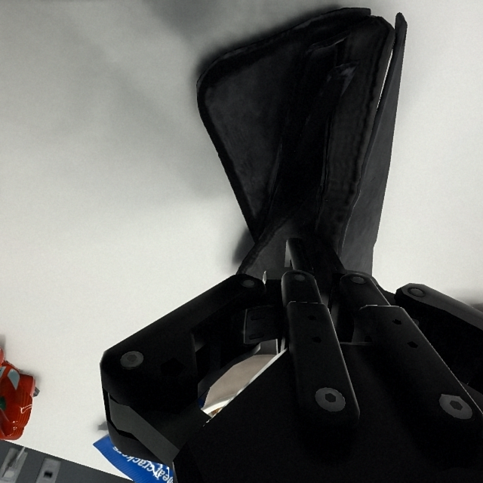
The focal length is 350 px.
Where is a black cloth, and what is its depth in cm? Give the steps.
Location: (307, 161)
Opposite edges: (206, 130), (391, 153)
Span in pixels = √((391 - 206)² + (153 - 130)²) = 186 px
Actual span ≈ 10.4 cm
Distance = focal length × actual span / span in pixels = 350 × 10.4 / 186 = 19.6 cm
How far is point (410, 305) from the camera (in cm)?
11.4
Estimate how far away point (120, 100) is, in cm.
20.2
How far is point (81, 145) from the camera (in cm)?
21.8
